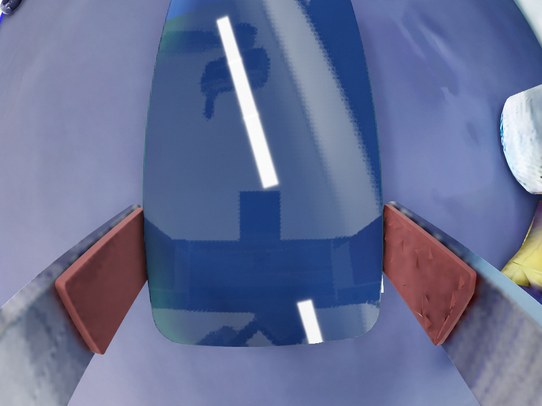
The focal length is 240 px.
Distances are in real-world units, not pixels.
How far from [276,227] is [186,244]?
0.087 feet

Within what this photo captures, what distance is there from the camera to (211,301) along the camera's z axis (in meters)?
0.068

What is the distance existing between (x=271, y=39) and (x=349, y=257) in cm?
7.6

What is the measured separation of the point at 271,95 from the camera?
7.0 cm

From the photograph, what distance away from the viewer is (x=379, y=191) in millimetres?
71

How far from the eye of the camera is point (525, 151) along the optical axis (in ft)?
0.298

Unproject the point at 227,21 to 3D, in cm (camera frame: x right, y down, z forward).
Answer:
(-1.6, -6.5, 7.0)

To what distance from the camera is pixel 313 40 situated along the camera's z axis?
0.072 m

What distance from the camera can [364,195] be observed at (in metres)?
0.071

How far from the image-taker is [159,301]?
0.219 ft

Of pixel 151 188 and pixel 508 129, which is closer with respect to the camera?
pixel 151 188

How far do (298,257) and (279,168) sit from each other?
0.086 feet

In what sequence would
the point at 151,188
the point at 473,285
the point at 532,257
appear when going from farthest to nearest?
the point at 532,257 > the point at 151,188 > the point at 473,285

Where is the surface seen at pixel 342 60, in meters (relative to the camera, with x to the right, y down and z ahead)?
(0.025, -0.049, 0.072)

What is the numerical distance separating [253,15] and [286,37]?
0.053ft

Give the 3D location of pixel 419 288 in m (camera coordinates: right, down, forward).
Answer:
(0.038, 0.022, 0.052)

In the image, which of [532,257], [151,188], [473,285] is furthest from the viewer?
[532,257]

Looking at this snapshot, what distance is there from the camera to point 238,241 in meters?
0.069

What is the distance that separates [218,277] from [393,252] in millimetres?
53

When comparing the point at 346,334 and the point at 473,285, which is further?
the point at 346,334

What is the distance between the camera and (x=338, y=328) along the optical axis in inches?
2.73
